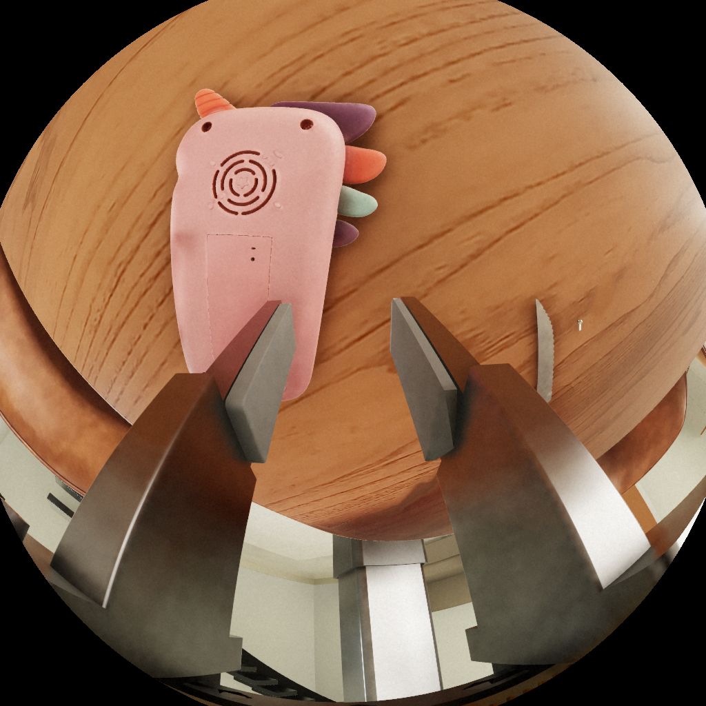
<question>Are you pointing at pixel <380, 296> closely enough that the miss is under 0.87 centimetres? (yes/no)</question>
<answer>no</answer>
<question>Are you pointing at the pink toy phone at pixel <243, 164> closely enough that the miss is under 4.7 centimetres? (yes/no)</question>
<answer>no</answer>
<question>Are you pointing at pixel <376, 117> closely enough that the miss is under 4 centimetres? (yes/no)</question>
<answer>no</answer>
<question>Compute the distance from the fingertips to pixel <638, 296>. Measure in cm. Round it. Spell it out.</question>
<answer>twenty-five centimetres</answer>
